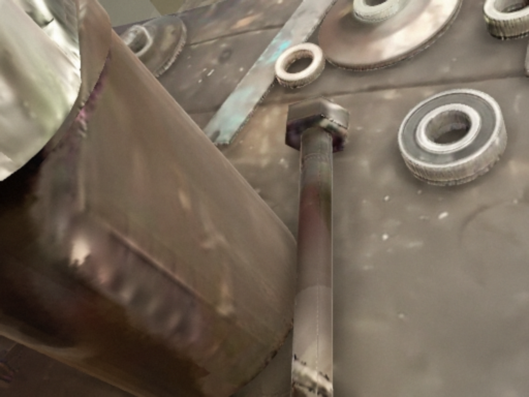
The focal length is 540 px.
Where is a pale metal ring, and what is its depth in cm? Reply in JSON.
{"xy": [319, 57], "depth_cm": 29.0}
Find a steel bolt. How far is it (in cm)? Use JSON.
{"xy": [312, 359], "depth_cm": 18.0}
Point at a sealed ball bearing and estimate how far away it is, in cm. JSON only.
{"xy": [486, 148], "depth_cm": 19.9}
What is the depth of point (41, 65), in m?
0.064
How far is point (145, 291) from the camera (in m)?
0.156
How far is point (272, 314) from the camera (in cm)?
19.9
